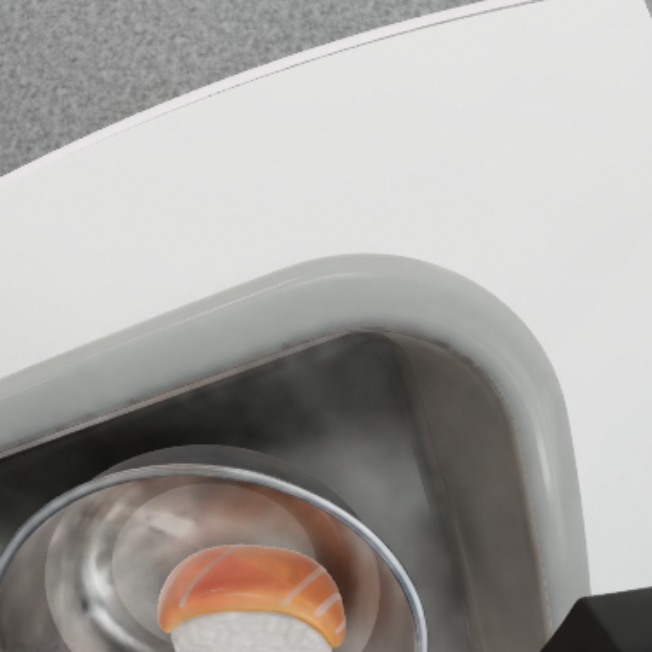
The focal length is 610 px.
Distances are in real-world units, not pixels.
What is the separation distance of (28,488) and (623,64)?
0.651 feet

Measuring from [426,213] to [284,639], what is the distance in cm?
12.4

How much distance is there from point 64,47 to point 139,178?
2.331ft

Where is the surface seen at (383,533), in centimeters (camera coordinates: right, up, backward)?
(2.0, -6.6, -19.0)

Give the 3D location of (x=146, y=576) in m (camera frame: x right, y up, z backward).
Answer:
(-0.057, -0.082, -0.182)

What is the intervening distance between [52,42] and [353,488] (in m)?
0.716

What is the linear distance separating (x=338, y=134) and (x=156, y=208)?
0.112ft

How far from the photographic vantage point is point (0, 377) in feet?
0.343

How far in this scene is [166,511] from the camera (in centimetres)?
17.8

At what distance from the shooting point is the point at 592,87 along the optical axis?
0.354 feet

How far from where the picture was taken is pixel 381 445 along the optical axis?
7.24 inches

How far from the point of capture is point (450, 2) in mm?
711

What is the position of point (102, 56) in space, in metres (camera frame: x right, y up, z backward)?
(-0.262, 0.339, -0.674)

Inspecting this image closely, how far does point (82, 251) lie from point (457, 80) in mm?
75

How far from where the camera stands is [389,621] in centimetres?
16.6

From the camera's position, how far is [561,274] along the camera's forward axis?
0.113 metres

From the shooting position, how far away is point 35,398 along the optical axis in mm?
101

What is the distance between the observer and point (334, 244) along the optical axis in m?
0.108
